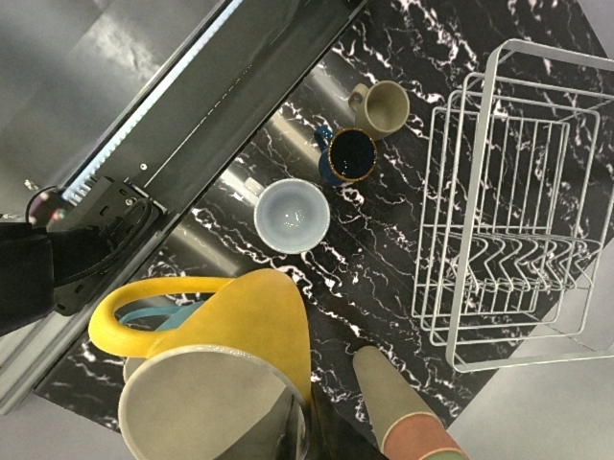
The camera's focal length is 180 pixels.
How far forward, along the gripper's axis, is the dark blue mug at pixel x=348, y=160 from the tips of the jaws?
About 9.4 inches along the axis.
Should the TCP slide left or right to align with the pinkish red cup at pixel x=399, y=443?
I'd say right.
For this frame, decide whether the end effector is aligned with the white cup at pixel x=288, y=207 to within 2 inches. Reply YES or NO.
NO.
Find the left/right offset of the tall beige cup at pixel x=393, y=391 relative to the tips of the gripper.
4.8 inches to the right, more or less.
how far in front of the tool tip is the pinkish red cup at pixel x=399, y=443, along the approach
Something like 2.6 inches.
Fingertip proximity: the white wire dish rack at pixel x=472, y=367 or the beige cup at pixel x=388, y=114?
The white wire dish rack is closer.
What left-right and up-down translation of the end effector aligns it with the dark blue mug at pixel x=348, y=160, leaving depth alone?
About 2.7 inches to the right and 5.3 inches up.
